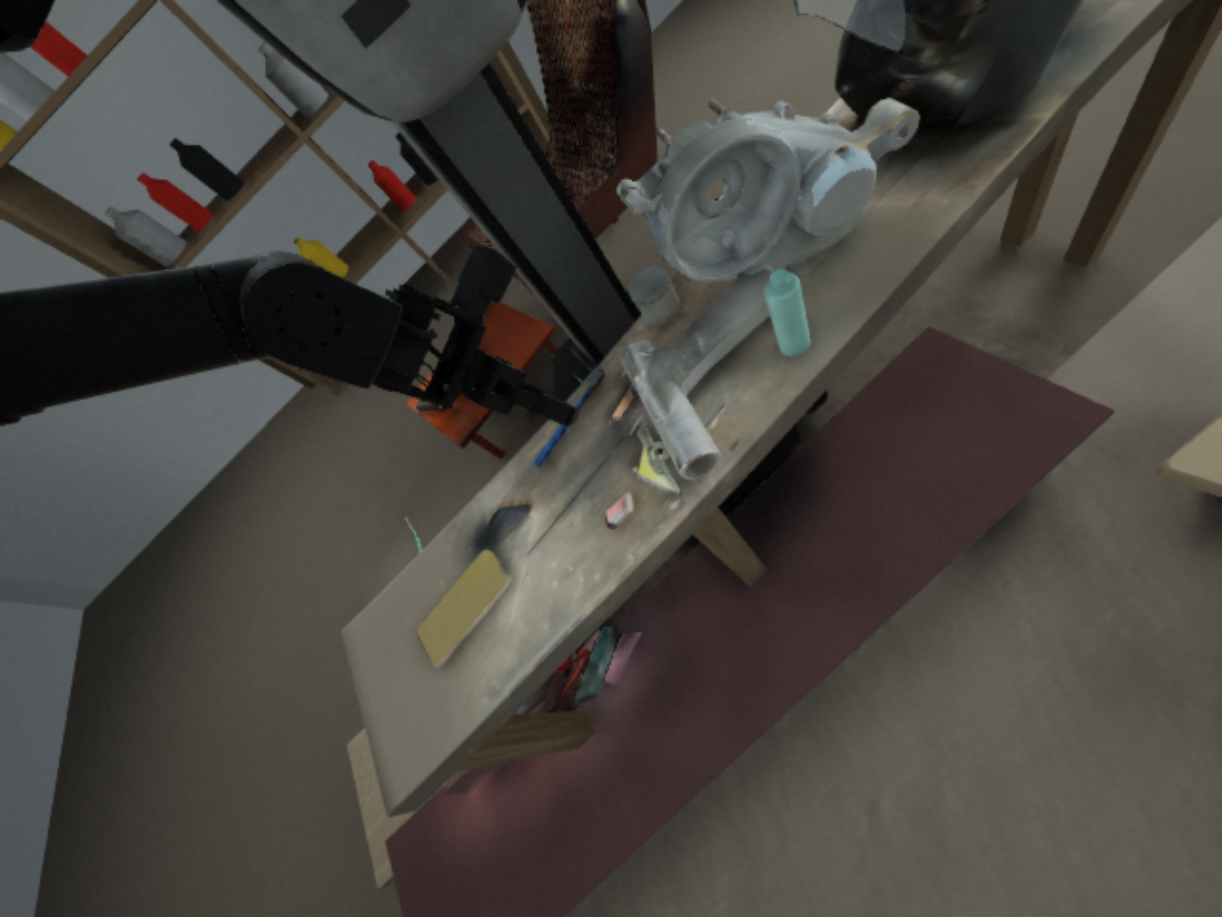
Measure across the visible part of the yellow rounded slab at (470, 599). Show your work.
Physical size ~ 15.3 cm
Edges: (426, 651), (501, 563)
Size in pixels = sqrt((501 - 426)**2 + (651 - 563)**2) = 116 px
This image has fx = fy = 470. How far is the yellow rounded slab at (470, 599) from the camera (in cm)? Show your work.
Distance = focal length * physical size / size in pixels = 470 * 15.3 / 116 = 62.0 cm
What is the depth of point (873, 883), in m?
0.83
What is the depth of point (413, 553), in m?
1.68
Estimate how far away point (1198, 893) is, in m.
0.68
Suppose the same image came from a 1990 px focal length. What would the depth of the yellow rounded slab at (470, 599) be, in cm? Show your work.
Distance = focal length * physical size / size in pixels = 1990 * 15.3 / 116 = 262.5 cm
